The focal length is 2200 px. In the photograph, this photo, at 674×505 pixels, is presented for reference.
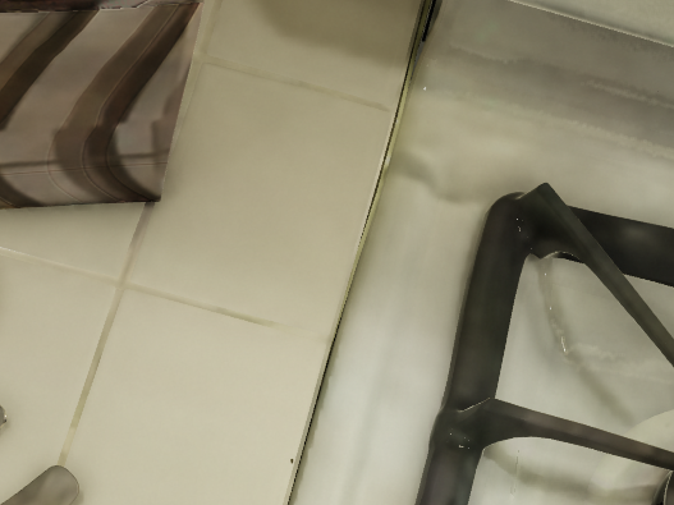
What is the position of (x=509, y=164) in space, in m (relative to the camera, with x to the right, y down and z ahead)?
(0.072, -0.037, 0.916)

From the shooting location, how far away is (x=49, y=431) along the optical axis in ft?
2.650

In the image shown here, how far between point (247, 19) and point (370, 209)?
0.096 metres

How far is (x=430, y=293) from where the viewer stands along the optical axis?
0.877 meters

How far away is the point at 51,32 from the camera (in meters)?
0.753

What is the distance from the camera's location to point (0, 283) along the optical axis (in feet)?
2.742

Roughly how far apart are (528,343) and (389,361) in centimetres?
6.4

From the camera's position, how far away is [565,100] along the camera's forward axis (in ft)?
3.035

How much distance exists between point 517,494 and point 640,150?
0.163 m

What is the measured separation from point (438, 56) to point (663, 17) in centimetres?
14.7

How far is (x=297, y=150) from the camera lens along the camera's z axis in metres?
0.884

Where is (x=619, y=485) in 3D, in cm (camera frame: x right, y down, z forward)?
(11.2, 9.2, 86.6)

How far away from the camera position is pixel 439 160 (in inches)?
35.84

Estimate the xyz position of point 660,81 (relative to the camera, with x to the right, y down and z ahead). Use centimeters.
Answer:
(13.5, -7.2, 91.2)

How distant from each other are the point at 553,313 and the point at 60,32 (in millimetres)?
255

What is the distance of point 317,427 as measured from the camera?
2.738 ft

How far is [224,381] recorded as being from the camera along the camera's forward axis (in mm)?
827
